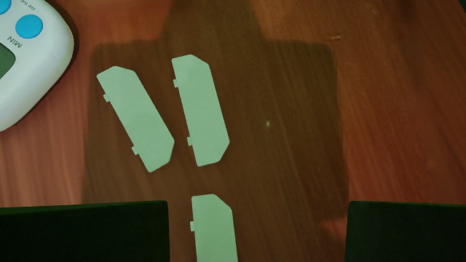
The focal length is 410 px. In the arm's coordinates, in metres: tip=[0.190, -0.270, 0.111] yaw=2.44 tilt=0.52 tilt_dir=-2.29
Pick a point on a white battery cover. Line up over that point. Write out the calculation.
White battery cover: pixel (210, 150)
Where the gripper would land: (243, 245)
Error right in the image ≈ -0.014 m
Error up in the image ≈ 0.039 m
Image right, in the arm's axes = (cos(yaw), sin(yaw)) = (cos(2.44), sin(2.44)) = (-0.764, 0.645)
Image up, in the arm's axes = (-sin(yaw), cos(yaw)) = (-0.645, -0.764)
Move = error right * image right + error up * image up = -0.014 * (-0.764, 0.645) + 0.039 * (-0.645, -0.764) = (-0.014, -0.039) m
New position = tip + move = (0.190, -0.270) + (-0.014, -0.039) = (0.176, -0.309) m
Distance to move = sqrt((-0.014)^2 + (-0.039)^2) = 0.041 m
Lined up before the move (within 0.02 m)? 0.041 >= 0.02, so no
